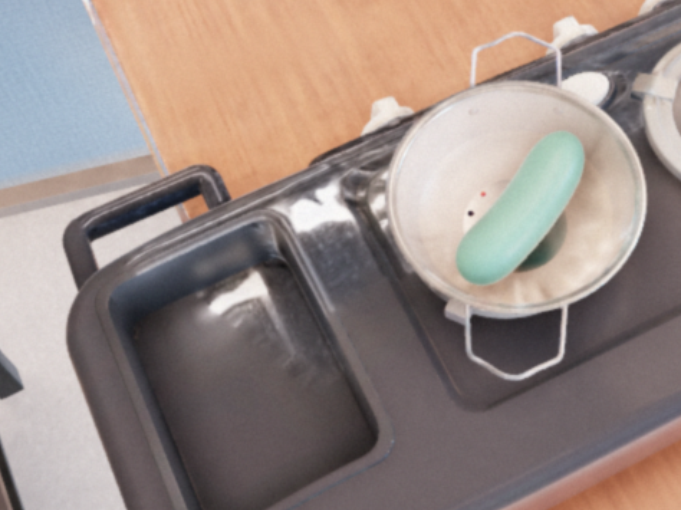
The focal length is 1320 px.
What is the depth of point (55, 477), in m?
1.25
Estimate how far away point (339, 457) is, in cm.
51.0
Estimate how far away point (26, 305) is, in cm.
134.0
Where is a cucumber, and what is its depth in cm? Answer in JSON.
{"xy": [533, 209], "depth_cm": 49.3}
